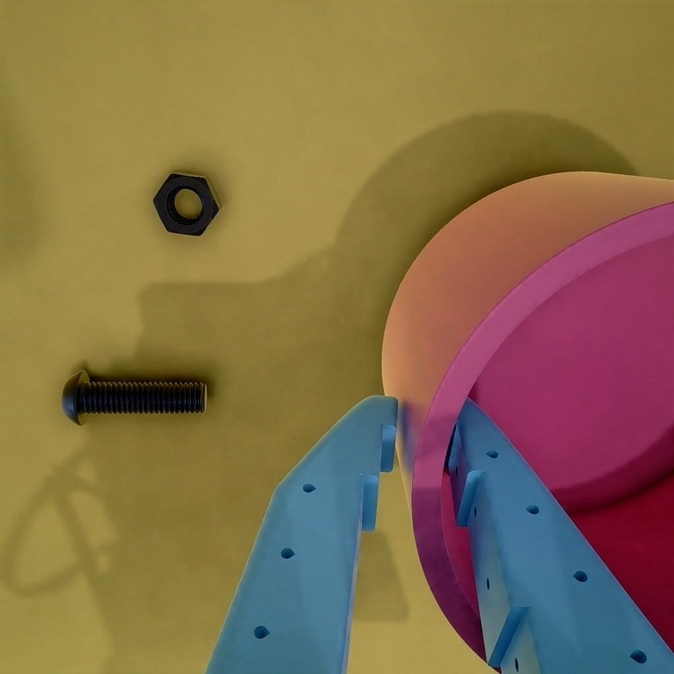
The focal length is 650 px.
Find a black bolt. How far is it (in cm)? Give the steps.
Position in the image: (85, 397)
Opposite edges: (61, 398), (206, 398)
Apparent span = 206 - 61 = 145 px
Actual span: about 3.4 cm
Distance = focal length * actual span / apparent span = 650 * 3.4 / 145 = 15.2 cm
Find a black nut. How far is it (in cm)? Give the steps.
Position in the image: (175, 226)
Opposite edges: (172, 173), (202, 233)
Apparent span = sqrt((202 - 172)^2 + (233 - 173)^2) = 67 px
Actual span: about 1.5 cm
Distance = focal length * actual span / apparent span = 650 * 1.5 / 67 = 14.6 cm
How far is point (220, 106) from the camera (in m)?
0.149
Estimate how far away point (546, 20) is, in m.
0.144
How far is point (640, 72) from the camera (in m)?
0.148
